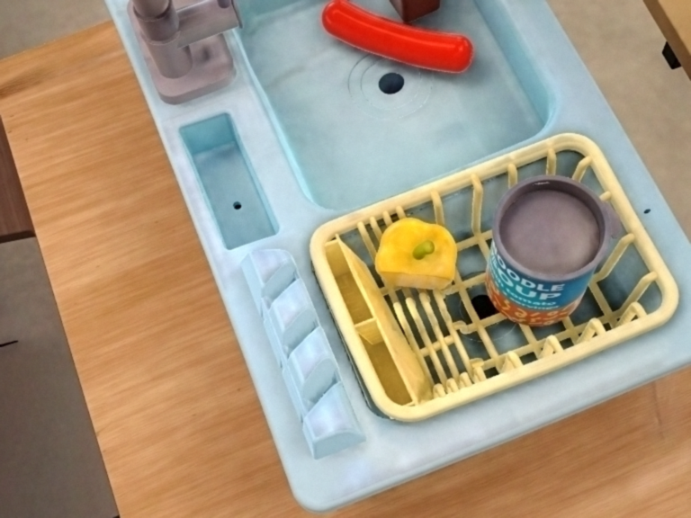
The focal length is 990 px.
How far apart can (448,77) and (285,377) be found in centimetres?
26.1

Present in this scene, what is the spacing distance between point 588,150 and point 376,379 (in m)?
0.191

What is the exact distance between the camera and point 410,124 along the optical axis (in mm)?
685

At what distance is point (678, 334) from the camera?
55.8 cm

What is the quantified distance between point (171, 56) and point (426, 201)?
18.0 centimetres

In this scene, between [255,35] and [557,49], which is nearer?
[557,49]

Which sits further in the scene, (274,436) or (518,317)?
(518,317)

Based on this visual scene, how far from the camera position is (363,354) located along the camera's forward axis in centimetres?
55.5

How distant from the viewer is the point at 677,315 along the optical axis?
56.2 cm

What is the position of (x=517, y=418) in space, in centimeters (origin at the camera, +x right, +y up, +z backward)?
(9.5, -8.8, -54.5)

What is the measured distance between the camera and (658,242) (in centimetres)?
58.1

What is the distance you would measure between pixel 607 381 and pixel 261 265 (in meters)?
0.205

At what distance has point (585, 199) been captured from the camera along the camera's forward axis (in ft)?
1.836

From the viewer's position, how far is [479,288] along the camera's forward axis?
25.07 inches

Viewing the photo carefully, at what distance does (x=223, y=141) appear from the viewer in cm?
66.2

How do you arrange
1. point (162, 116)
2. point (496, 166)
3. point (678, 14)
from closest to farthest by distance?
point (496, 166) → point (162, 116) → point (678, 14)

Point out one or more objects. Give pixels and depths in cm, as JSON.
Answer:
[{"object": "yellow bell pepper", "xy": [411, 253], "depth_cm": 56.8}, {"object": "red sausage", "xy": [453, 49], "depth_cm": 67.1}, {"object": "yellow dish rack", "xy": [364, 315], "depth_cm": 60.9}]

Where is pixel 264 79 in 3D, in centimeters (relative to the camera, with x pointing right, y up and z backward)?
(-5.8, 12.8, -70.8)
